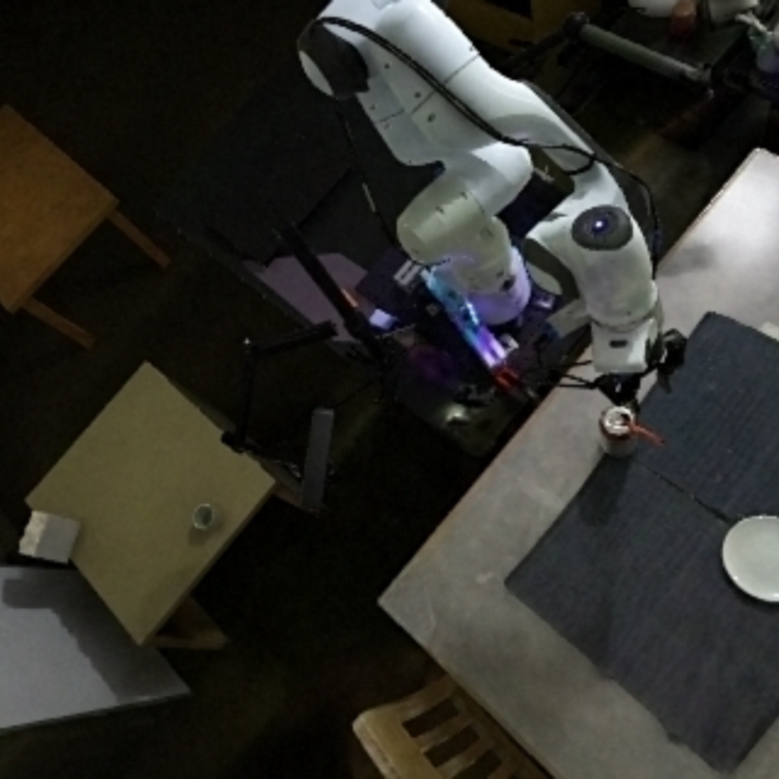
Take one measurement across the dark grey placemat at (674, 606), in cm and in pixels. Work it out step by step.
Real size ~ 29.0 cm
Opposite edges: (616, 681), (722, 546)
Size in the image = sqrt((722 - 616)**2 + (681 - 546)**2) = 172 px
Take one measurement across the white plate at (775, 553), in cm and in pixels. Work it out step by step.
Real size ~ 13.8 cm
Opposite edges: (770, 516), (770, 601)
Size in the image = 601 - 516 = 85 px
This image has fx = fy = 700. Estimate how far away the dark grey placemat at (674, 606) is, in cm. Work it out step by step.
Depth = focal length * real size / size in the image = 700 * 29.0 / 172 = 118.0 cm
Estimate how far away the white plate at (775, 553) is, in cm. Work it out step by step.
Depth = focal length * real size / size in the image = 700 * 13.8 / 85 = 113.6 cm
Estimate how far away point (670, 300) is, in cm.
138.3
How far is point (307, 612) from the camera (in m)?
2.165
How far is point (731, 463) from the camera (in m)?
1.238
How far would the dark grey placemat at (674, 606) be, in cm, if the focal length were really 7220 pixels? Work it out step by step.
Depth = focal length * real size / size in the image = 7220 * 29.0 / 172 = 1217.3 cm
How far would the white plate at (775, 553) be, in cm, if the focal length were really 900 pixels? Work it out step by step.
Depth = focal length * real size / size in the image = 900 * 13.8 / 85 = 146.1 cm
